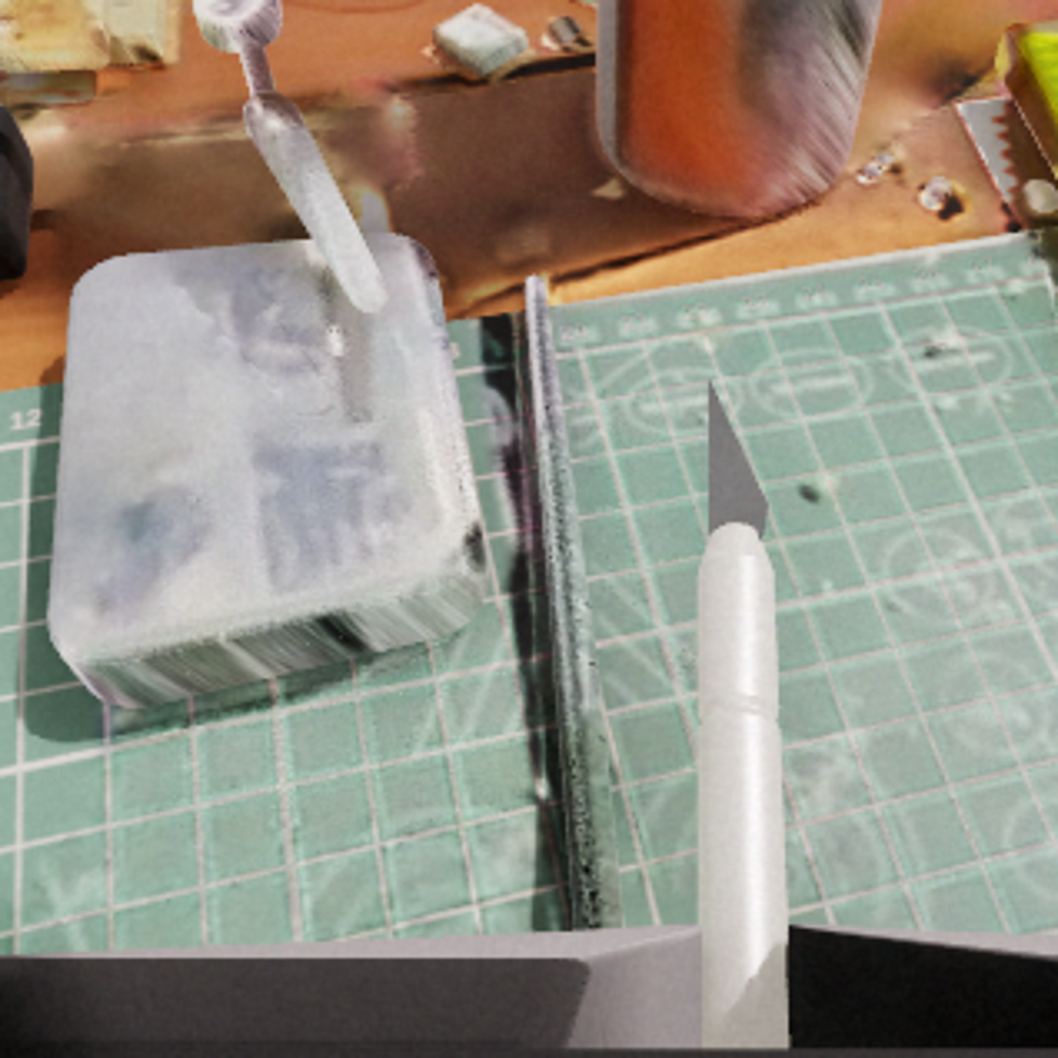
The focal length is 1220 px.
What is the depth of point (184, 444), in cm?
15.7
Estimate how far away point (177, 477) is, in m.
0.15
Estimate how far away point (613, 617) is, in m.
0.16
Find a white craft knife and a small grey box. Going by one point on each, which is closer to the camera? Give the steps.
White craft knife: pixel (726, 677), depth ≈ 11.8 cm
Small grey box: pixel (327, 507), depth ≈ 15.3 cm
Comparison: 11.8 < 15.3
Closer to the camera: white craft knife
